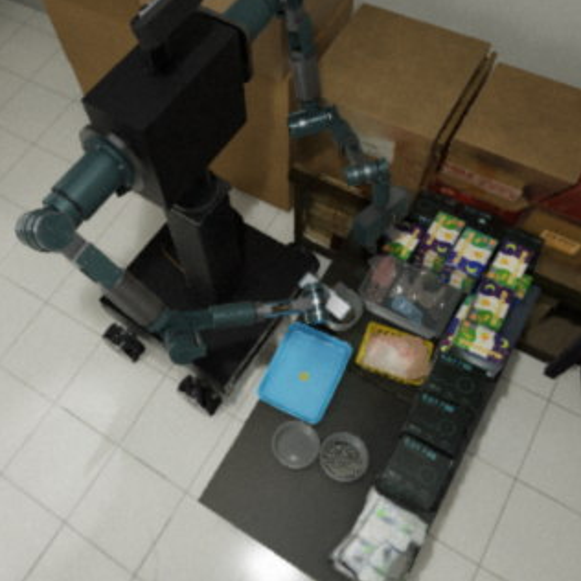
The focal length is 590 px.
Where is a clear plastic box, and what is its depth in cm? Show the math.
Position in the image: (429, 324)
Edges: (395, 323), (420, 269)
Size in the image = sqrt((420 - 395)**2 + (323 - 269)**2) = 60 px
Real size ~ 17.0 cm
Distance = focal length * real size / size in the image = 590 * 17.0 / 60 = 167.2 cm
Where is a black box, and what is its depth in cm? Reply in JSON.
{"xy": [462, 379], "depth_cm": 145.7}
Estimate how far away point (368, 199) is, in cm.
188.5
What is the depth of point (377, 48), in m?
1.721
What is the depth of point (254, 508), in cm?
151.2
